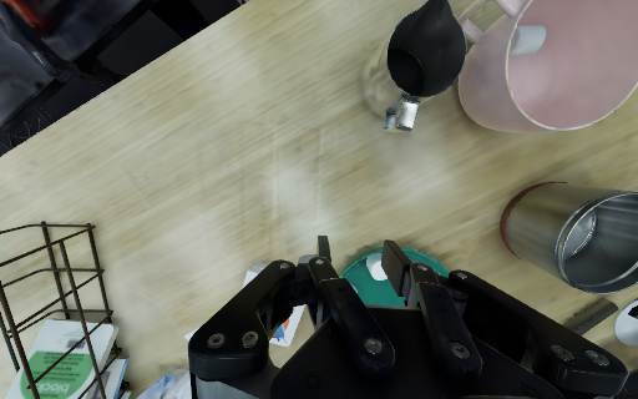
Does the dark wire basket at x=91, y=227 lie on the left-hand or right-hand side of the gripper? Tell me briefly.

My answer: left.

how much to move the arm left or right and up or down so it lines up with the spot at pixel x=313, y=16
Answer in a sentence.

Move the gripper 3.1 cm to the left and 21.9 cm up.

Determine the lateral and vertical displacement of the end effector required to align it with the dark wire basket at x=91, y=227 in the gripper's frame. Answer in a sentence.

In the tool frame, pointing the fingers straight at the dark wire basket at x=91, y=227 calls for a shift of 32.3 cm to the left and 2.9 cm down.

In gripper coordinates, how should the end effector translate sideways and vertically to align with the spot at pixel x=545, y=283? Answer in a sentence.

The in-plane displacement from the gripper axis to the spot at pixel x=545, y=283 amounts to 31.8 cm to the right and 12.8 cm down.

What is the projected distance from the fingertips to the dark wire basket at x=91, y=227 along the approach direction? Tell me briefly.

12.5 cm forward.

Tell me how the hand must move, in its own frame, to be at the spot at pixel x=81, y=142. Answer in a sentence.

Measured from the fingertips in the tool frame, the spot at pixel x=81, y=142 lies 32.4 cm to the left, 7.9 cm up and 14.0 cm forward.

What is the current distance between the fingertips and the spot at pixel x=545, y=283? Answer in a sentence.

Distance is 37.1 cm.

